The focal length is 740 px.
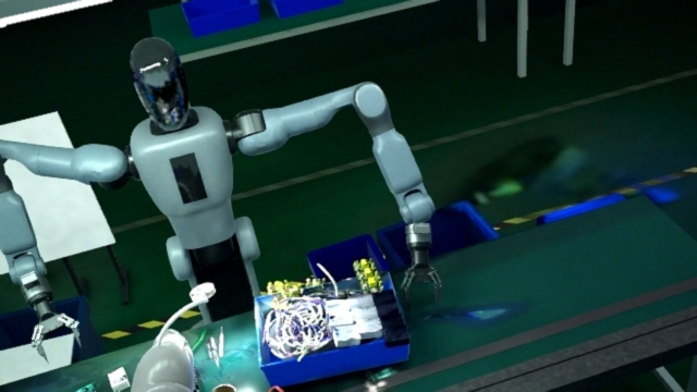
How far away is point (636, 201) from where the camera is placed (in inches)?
97.24

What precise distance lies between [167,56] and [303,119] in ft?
1.407

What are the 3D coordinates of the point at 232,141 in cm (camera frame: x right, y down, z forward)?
(-33.0, -15.6, 211.2)

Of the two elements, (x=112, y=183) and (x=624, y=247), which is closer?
(x=112, y=183)

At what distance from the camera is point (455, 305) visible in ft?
7.216

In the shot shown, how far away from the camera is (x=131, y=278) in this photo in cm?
361.7

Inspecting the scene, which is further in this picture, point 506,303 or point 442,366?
point 506,303

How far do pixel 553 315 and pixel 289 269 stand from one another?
1.645 meters

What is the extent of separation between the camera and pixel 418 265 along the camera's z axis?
215.8cm

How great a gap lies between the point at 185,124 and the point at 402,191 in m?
0.647

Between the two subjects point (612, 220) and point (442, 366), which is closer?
point (442, 366)

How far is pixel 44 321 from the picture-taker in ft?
6.975

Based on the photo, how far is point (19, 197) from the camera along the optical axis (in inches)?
84.33

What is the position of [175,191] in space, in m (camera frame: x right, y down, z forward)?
(-0.483, -0.014, 2.077)

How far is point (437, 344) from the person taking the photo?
2.088m

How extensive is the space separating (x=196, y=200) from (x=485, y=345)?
2.968 ft

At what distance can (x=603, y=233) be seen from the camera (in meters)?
2.367

